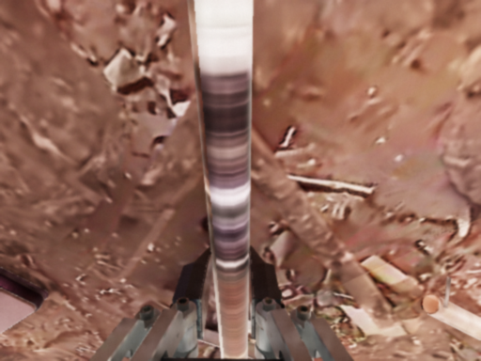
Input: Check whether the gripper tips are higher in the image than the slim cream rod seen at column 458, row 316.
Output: Yes
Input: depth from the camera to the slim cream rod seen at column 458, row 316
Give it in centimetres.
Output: Approximately 25.8 centimetres
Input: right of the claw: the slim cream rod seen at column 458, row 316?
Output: Yes
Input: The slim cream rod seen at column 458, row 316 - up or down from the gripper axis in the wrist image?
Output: Down
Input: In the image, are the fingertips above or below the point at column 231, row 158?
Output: Below
